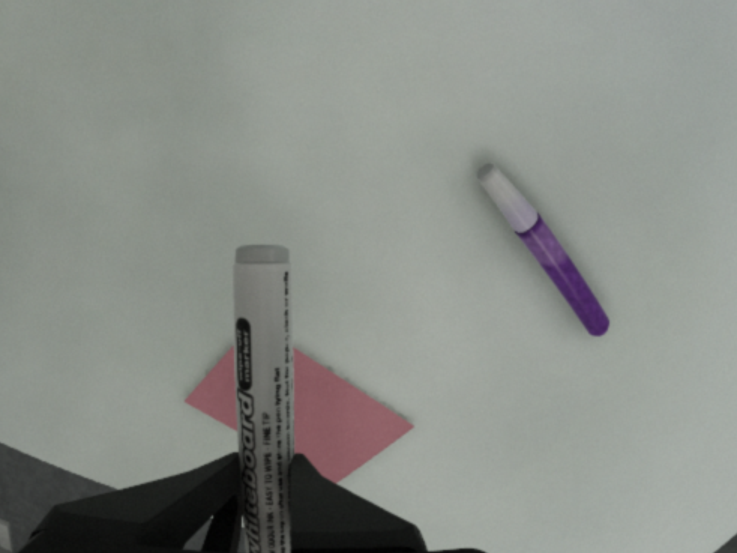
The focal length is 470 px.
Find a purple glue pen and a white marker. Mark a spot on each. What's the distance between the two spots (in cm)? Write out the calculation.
Purple glue pen: at (554, 269), depth ≈ 21.3 cm
White marker: at (264, 410), depth ≈ 12.2 cm
Gap across the image ≈ 14.3 cm
Depth gap = 21.3 − 12.2 = 9.1 cm
Distance = √(gap across the image² + depth gap²) = √(14.3² + 9.1²) = 16.9 cm
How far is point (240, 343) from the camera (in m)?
0.121
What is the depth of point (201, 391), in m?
0.267
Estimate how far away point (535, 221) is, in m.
0.199
